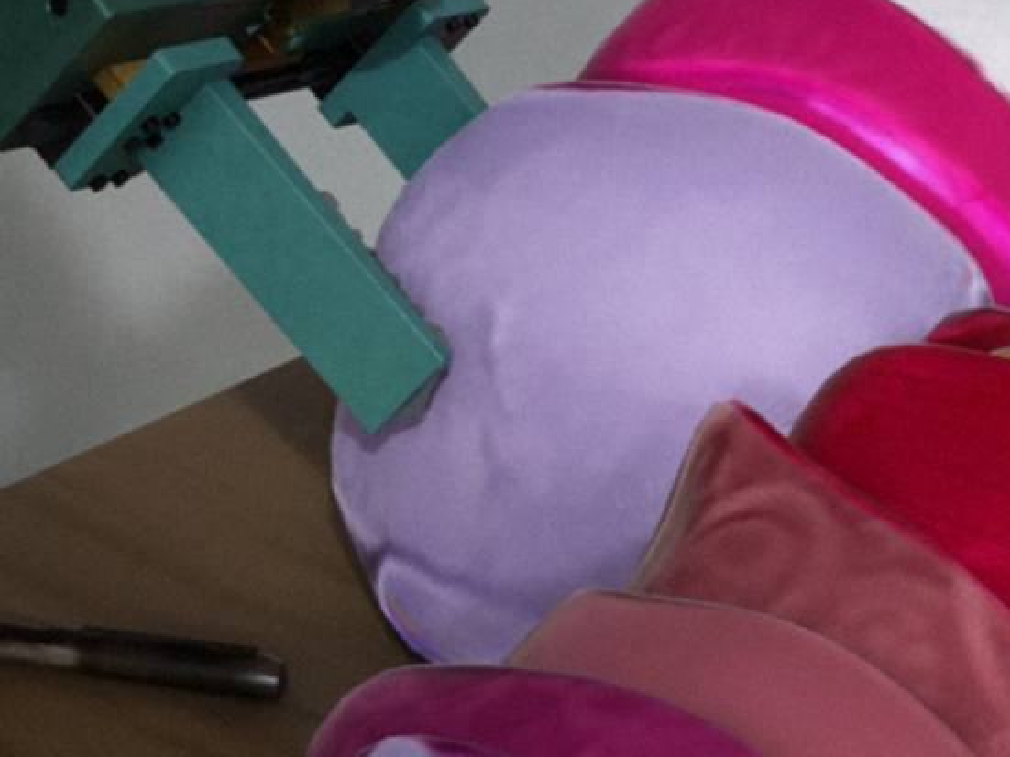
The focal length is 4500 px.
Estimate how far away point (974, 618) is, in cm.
77.5
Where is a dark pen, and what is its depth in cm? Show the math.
Location: (131, 653)
Edge pixels: (139, 685), (146, 632)
Size in pixels = sqrt((146 - 139)**2 + (685 - 632)**2) = 53 px
Actual size ~ 1.1 cm
Depth = focal length * actual size / size in pixels = 4500 * 1.1 / 53 = 93.4 cm
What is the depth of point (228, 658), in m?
0.925
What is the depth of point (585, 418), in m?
0.915
